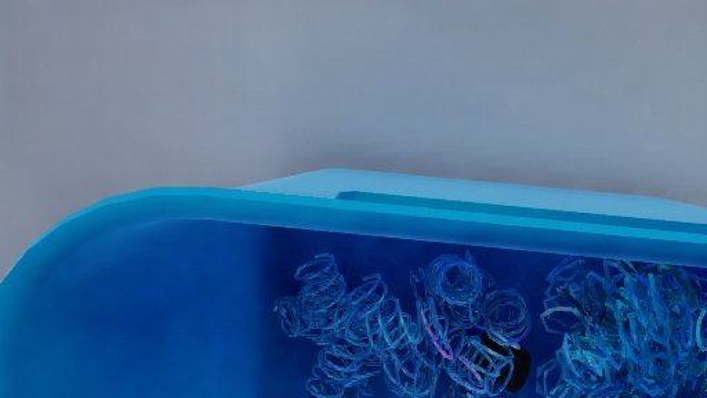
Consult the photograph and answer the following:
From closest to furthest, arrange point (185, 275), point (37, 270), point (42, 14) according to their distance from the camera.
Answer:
point (37, 270)
point (185, 275)
point (42, 14)

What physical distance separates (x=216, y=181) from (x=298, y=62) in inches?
1.02

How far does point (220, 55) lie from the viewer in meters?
0.130

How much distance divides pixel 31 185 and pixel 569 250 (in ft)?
0.349

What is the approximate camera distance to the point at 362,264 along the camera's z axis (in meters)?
0.139

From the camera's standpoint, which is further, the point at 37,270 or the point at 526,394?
the point at 526,394

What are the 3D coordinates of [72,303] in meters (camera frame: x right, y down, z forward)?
(-0.029, 0.011, 0.080)

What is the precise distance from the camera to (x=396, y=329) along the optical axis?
4.92 inches

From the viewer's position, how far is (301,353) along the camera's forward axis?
0.477ft

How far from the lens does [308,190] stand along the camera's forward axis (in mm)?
87

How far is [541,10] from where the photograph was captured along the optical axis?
0.125 meters

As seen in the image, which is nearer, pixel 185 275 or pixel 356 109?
pixel 185 275

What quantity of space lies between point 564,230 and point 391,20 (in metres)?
0.071

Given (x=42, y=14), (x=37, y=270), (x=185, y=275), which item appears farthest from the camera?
(x=42, y=14)

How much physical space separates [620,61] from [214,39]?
0.220 ft

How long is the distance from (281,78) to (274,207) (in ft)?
0.228

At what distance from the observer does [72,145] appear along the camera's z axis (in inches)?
5.39

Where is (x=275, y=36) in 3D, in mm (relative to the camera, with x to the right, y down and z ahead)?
(-13, -27, 129)

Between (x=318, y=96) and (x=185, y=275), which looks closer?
(x=185, y=275)

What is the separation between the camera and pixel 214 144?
5.33 inches

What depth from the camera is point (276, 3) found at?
12.7 centimetres

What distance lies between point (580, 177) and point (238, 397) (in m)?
0.070

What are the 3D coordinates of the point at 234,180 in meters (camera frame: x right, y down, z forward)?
(-0.021, -0.003, 0.137)
